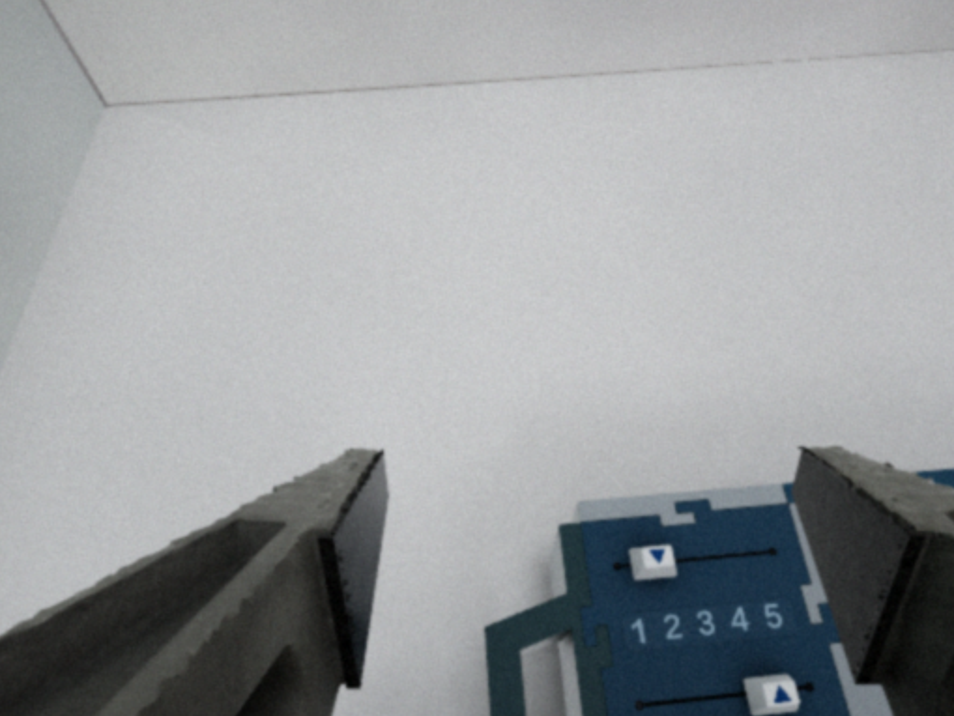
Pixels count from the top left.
### Estimate the left/right move needed to align the gripper with the spot at column 358, row 247. Spell it out.
One hundred twenty-six millimetres left

### Say how far the tool tip is from the spot at column 537, row 675. Spell it out.
Three hundred six millimetres

### Depth to the spot at column 358, row 247, please. Spell it out.
Four hundred eighty-one millimetres

